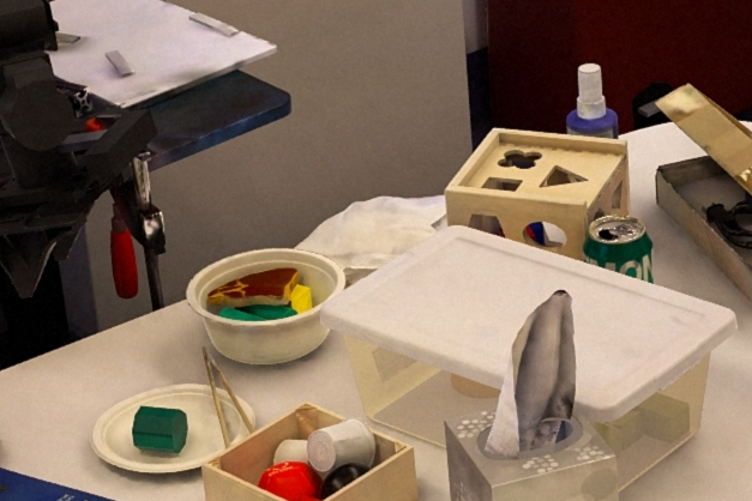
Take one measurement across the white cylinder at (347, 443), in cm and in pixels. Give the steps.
Actual span: about 5.9 cm
Opposite edges: (307, 448), (373, 440)
Span in the image = sqrt((373 - 307)^2 + (448 - 440)^2) = 66 px
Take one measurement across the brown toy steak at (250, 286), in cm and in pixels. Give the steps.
Actual span: about 7.9 cm
Opposite edges: (216, 288), (296, 285)
Span in the image = sqrt((296 - 216)^2 + (288 - 285)^2) = 80 px
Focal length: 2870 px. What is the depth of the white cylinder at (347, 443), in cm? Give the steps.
Distance = focal length * actual span / span in the image = 2870 * 5.9 / 66 = 256.6 cm
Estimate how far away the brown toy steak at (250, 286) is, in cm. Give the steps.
Distance = focal length * actual span / span in the image = 2870 * 7.9 / 80 = 283.4 cm
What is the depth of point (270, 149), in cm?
424.3
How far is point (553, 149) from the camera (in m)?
2.82
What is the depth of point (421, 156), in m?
4.43
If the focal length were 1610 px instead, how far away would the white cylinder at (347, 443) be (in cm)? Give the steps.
Distance = focal length * actual span / span in the image = 1610 * 5.9 / 66 = 143.9 cm
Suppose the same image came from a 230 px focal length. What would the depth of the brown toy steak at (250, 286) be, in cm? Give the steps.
Distance = focal length * actual span / span in the image = 230 * 7.9 / 80 = 22.7 cm
